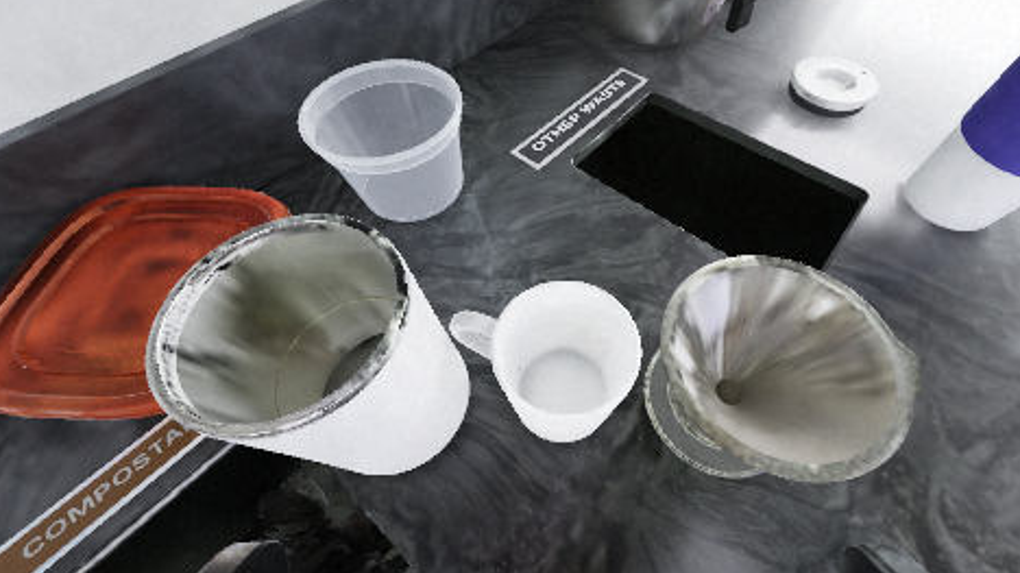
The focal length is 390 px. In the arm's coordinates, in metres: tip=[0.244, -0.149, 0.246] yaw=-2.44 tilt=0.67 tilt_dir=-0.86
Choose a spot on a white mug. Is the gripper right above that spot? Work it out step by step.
White mug: pixel (576, 358)
Going straight down, the gripper lands at: (554, 520)
Gap right in the image ≈ 0.016 m
Gap up in the image ≈ 0.096 m
Image right, in the arm's axes = (cos(yaw), sin(yaw)) = (cos(-2.44), sin(-2.44)) = (-0.764, -0.645)
Image up, in the arm's axes = (-sin(yaw), cos(yaw)) = (0.645, -0.764)
Move = gap right × image right + gap up × image up = 0.016 × (-0.764, -0.645) + 0.096 × (0.645, -0.764) = (0.050, -0.084) m
Target = tip + move = (0.244, -0.149) + (0.050, -0.084) = (0.294, -0.233) m
Length of the move = √(0.050² + (-0.084)²) = 0.098 m
Lined up (within 0.02 m)? 0.098 ≥ 0.02, so no
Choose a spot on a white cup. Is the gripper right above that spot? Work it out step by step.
White cup: pixel (256, 340)
Going straight down, the gripper lands at: (554, 520)
Gap right in the image ≈ -0.143 m
Gap up in the image ≈ 0.077 m
Image right, in the arm's axes = (cos(yaw), sin(yaw)) = (cos(-2.44), sin(-2.44)) = (-0.764, -0.645)
Image up, in the arm's axes = (-sin(yaw), cos(yaw)) = (0.645, -0.764)
Move = gap right × image right + gap up × image up = -0.143 × (-0.764, -0.645) + 0.077 × (0.645, -0.764) = (0.159, 0.033) m
Target = tip + move = (0.244, -0.149) + (0.159, 0.033) = (0.403, -0.116) m
Length of the move = √(0.159² + 0.033²) = 0.162 m
Lined up (within 0.02 m)? 0.162 ≥ 0.02, so no
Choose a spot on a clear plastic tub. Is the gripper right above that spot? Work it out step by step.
Clear plastic tub: pixel (399, 123)
Going straight down, the gripper lands at: (554, 520)
Gap right in the image ≈ -0.137 m
Gap up in the image ≈ 0.311 m
Image right, in the arm's axes = (cos(yaw), sin(yaw)) = (cos(-2.44), sin(-2.44)) = (-0.764, -0.645)
Image up, in the arm's axes = (-sin(yaw), cos(yaw)) = (0.645, -0.764)
Move = gap right × image right + gap up × image up = -0.137 × (-0.764, -0.645) + 0.311 × (0.645, -0.764) = (0.305, -0.149) m
Target = tip + move = (0.244, -0.149) + (0.305, -0.149) = (0.549, -0.298) m
Length of the move = √(0.305² + (-0.149)²) = 0.339 m
Lined up (within 0.02 m)? 0.339 ≥ 0.02, so no
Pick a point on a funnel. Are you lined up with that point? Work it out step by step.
Funnel: pixel (844, 410)
Going straight down, the gripper lands at: (554, 520)
Gap right in the image ≈ 0.139 m
Gap up in the image ≈ 0.046 m
Image right, in the arm's axes = (cos(yaw), sin(yaw)) = (cos(-2.44), sin(-2.44)) = (-0.764, -0.645)
Image up, in the arm's axes = (-sin(yaw), cos(yaw)) = (0.645, -0.764)
Move = gap right × image right + gap up × image up = 0.139 × (-0.764, -0.645) + 0.046 × (0.645, -0.764) = (-0.077, -0.125) m
Target = tip + move = (0.244, -0.149) + (-0.077, -0.125) = (0.167, -0.274) m
Length of the move = √((-0.077)² + (-0.125)²) = 0.147 m
Lined up (within 0.02 m)? 0.147 ≥ 0.02, so no
